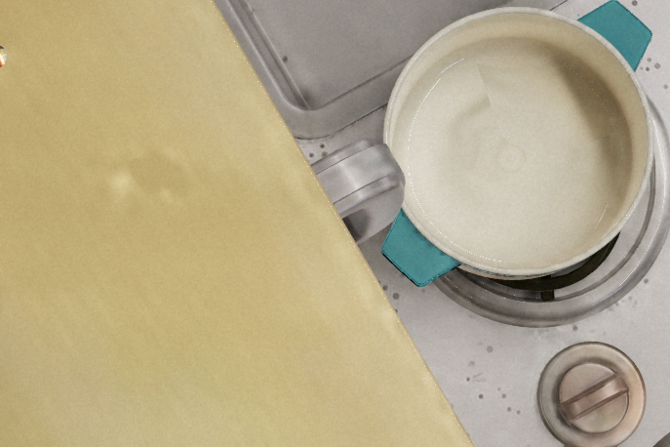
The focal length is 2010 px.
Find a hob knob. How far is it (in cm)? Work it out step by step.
Location: (604, 395)
Edges: (555, 398), (629, 398)
Apparent size = 629 - 555 = 74 px
True size: about 3.5 cm
Distance from the camera = focal length * true size / apparent size = 2010 * 3.5 / 74 = 95.1 cm
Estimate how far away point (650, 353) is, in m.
0.981
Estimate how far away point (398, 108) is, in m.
0.949
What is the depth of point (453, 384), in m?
0.973
